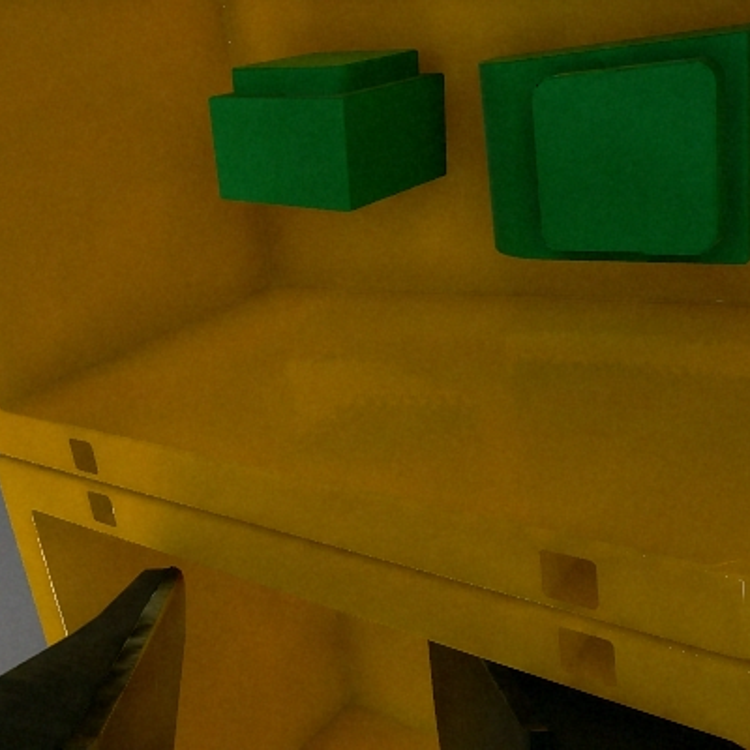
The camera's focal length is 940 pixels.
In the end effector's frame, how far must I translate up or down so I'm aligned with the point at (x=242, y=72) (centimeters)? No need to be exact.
It's 10 centimeters up in the gripper's frame.
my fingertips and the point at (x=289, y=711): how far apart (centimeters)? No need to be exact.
Looks like 9 centimeters.
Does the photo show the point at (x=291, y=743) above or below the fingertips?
The point at (x=291, y=743) appears below the fingertips in the photo.
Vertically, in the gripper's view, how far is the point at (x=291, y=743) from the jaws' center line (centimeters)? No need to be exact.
6 centimeters down relative to the gripper axis.
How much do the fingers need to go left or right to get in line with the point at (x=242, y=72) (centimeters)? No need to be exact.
Around 1 centimeter left.
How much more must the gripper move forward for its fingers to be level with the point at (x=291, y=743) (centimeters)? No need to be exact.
Roughly 8 centimeters ahead of the tips.
